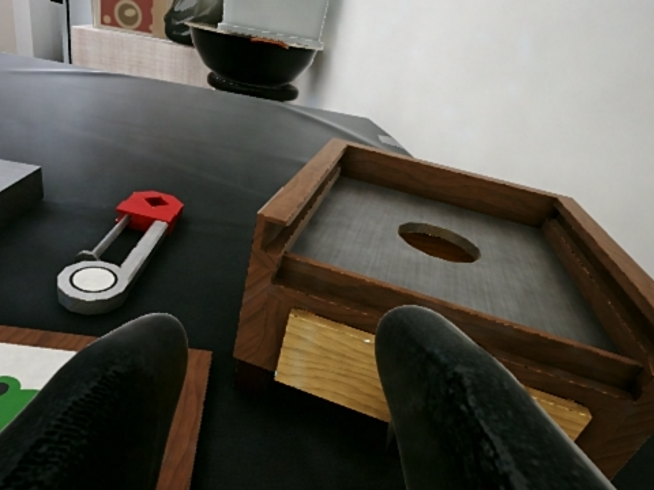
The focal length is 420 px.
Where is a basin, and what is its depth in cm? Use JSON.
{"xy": [250, 59], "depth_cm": 117.9}
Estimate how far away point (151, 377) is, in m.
0.063
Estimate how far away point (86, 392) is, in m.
0.051
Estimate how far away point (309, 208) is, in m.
0.192
